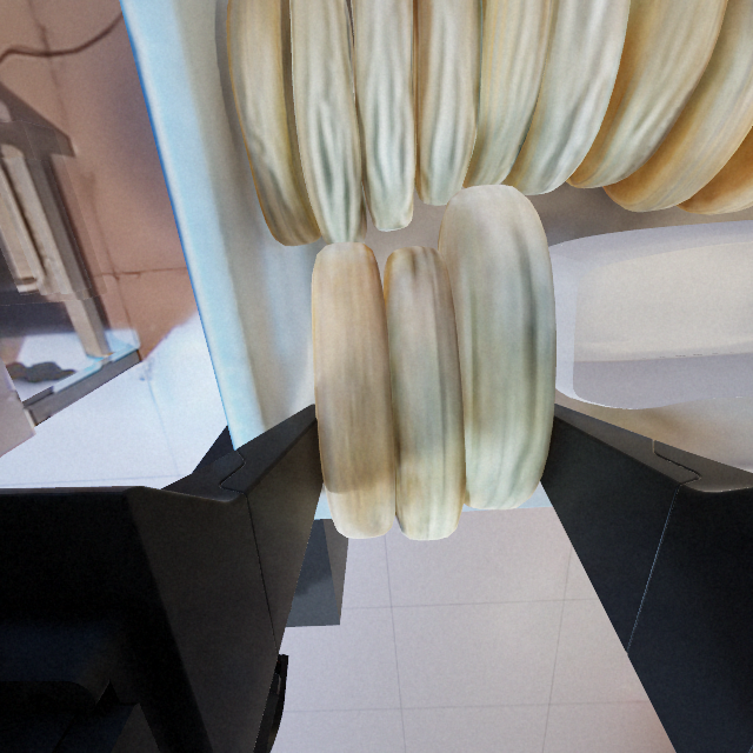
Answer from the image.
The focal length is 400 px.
Q: how much the gripper must go left-right, up-down and front-back for touching the cookie located at (x=378, y=26)? (in centimetres)
A: 1.4 centimetres to the left, 11.1 centimetres up, 6.8 centimetres forward
Q: How do I reposition the tool tip sideways and up or down so it's aimed at point (x=450, y=59)? (in centimetres)
A: 1.1 centimetres to the right, 10.2 centimetres up
Q: is point (x=153, y=110) on the gripper's right side
A: nope
